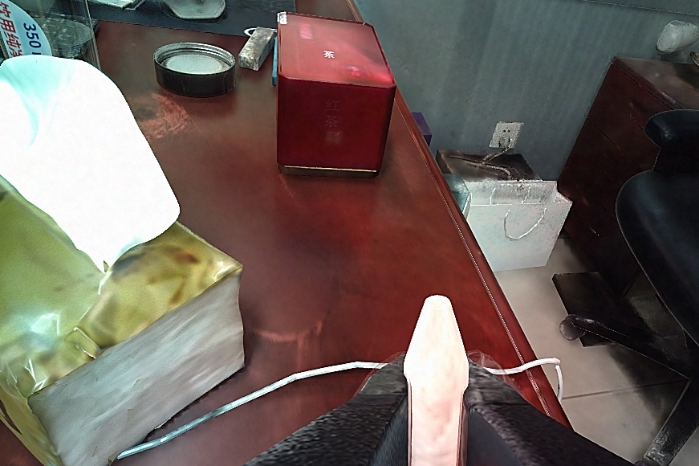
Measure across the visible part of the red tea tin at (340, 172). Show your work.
Physical size: about 9.2 cm
Endpoints: (277, 168), (377, 175)
Apparent size = sqrt((377 - 277)^2 + (175 - 168)^2) = 100 px
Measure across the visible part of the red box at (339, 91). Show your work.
Physical size: about 9.6 cm
Endpoints: (276, 89), (394, 94)
Apparent size = sqrt((394 - 276)^2 + (94 - 89)^2) = 118 px
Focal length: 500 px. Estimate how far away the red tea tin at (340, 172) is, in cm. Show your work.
Depth = focal length * physical size / apparent size = 500 * 9.2 / 100 = 46.0 cm
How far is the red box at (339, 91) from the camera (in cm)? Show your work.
Depth = focal length * physical size / apparent size = 500 * 9.6 / 118 = 40.7 cm
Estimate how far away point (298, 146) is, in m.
0.43
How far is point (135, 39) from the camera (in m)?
0.59
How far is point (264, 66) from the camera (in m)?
0.61
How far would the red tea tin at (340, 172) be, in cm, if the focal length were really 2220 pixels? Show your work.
Depth = focal length * physical size / apparent size = 2220 * 9.2 / 100 = 204.2 cm
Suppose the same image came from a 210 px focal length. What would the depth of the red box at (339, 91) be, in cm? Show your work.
Depth = focal length * physical size / apparent size = 210 * 9.6 / 118 = 17.1 cm
